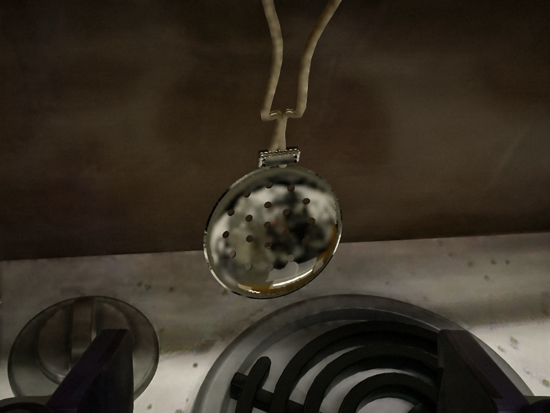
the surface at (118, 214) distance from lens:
25 centimetres
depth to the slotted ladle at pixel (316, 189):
19 centimetres
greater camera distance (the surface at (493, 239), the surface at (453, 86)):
the surface at (493, 239)
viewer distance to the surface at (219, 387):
22 centimetres
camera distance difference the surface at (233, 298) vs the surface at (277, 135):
10 centimetres
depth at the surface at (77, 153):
23 centimetres
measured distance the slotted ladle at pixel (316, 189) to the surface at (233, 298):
9 centimetres
